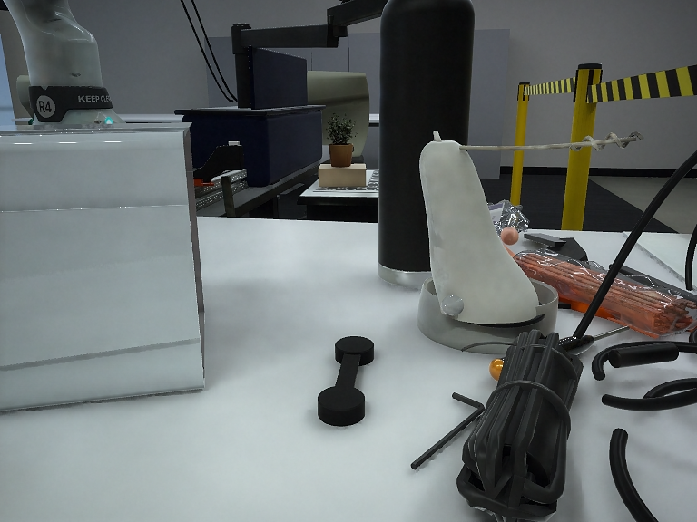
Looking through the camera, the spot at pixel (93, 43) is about 91.7 cm away.
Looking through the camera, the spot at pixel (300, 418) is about 27.7 cm away.
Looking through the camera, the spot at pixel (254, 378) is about 31.6 cm away.
